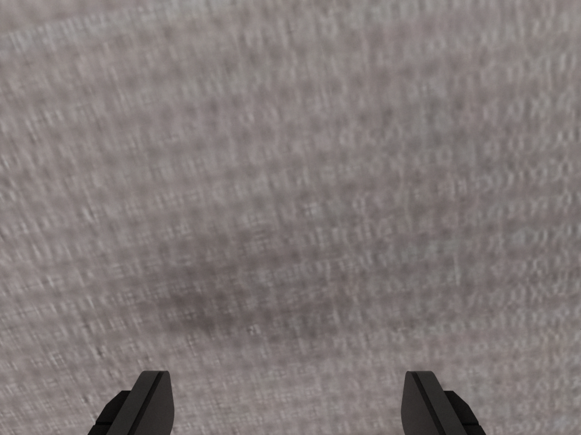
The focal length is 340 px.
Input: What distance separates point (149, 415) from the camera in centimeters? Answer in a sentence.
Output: Measured from the camera, point (149, 415) is 9.0 cm away.
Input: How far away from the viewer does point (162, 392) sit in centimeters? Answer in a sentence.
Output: In this image, the depth of point (162, 392) is roughly 10.0 cm.
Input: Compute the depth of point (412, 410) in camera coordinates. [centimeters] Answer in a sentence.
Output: Looking through the camera, point (412, 410) is about 9.9 cm away.
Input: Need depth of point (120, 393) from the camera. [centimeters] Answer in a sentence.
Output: Relative to the camera, point (120, 393) sits at a depth of 9.8 cm.
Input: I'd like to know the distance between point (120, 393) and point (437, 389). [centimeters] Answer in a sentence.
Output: Taking depth into account, point (120, 393) and point (437, 389) are 8.9 cm apart.
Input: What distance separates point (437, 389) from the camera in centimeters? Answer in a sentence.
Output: The distance from the camera to point (437, 389) comes out to 9.5 cm.
